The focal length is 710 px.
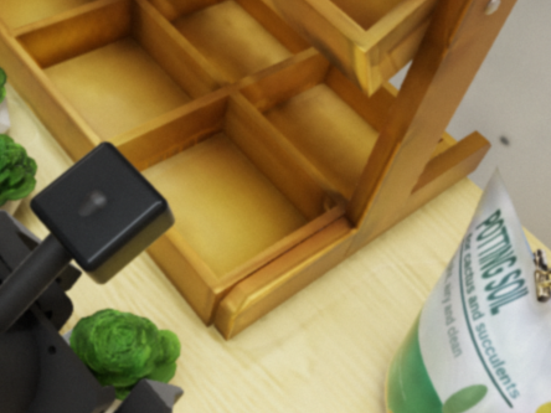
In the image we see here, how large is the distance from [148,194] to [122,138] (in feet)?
0.77

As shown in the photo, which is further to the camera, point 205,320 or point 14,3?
point 14,3

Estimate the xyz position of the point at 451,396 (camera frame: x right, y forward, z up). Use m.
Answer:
(0.093, 0.382, -0.100)

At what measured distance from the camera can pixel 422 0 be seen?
34.3 cm

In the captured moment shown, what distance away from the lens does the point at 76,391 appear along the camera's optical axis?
285 mm

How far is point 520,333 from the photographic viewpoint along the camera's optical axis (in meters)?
0.35

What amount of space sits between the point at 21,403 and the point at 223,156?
30.7cm

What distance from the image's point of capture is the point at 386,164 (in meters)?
0.44

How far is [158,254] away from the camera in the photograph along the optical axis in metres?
0.48

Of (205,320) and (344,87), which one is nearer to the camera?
(205,320)

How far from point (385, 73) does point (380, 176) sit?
0.09 meters

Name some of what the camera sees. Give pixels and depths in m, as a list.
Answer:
- green succulent (6,182): 0.460 m

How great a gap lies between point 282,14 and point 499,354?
0.22m

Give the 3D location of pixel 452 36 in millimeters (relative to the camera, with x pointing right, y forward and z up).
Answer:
(88, 357, 85)

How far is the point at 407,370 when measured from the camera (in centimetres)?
41.9

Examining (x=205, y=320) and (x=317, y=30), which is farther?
(x=205, y=320)

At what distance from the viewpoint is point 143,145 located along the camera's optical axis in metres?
0.51

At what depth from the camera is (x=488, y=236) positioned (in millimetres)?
388
